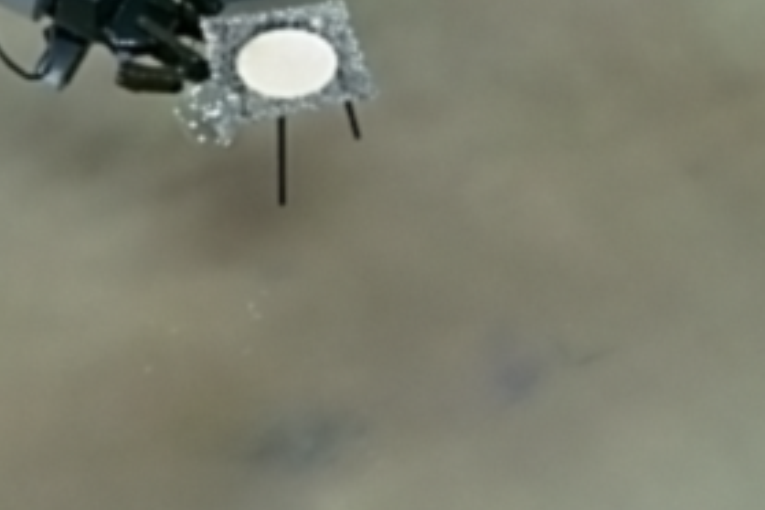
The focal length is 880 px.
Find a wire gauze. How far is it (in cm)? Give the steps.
Position in the image: (278, 67)
Opposite edges: (211, 73), (359, 43)
Size in pixels = sqrt((359 - 211)**2 + (73 - 43)**2) = 151 px
True size ~ 12.5 cm
Depth = focal length * true size / size in pixels = 880 * 12.5 / 151 = 72.8 cm
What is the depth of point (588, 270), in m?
0.896
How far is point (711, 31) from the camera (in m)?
1.119
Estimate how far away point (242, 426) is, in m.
0.797
